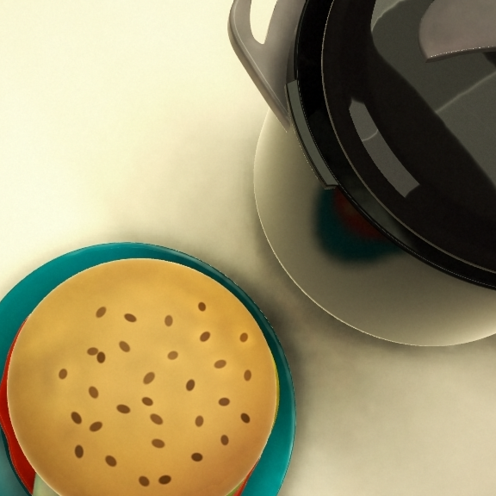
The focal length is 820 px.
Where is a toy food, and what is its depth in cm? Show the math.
Position in the image: (202, 402)
Edges: (7, 377), (275, 377)
Size in pixels = 275 - 7 = 268 px
Real size: about 6.4 cm
Depth = focal length * real size / size in pixels = 820 * 6.4 / 268 = 19.6 cm
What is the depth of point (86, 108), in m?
0.285
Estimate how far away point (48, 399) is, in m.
0.190
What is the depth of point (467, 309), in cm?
21.1
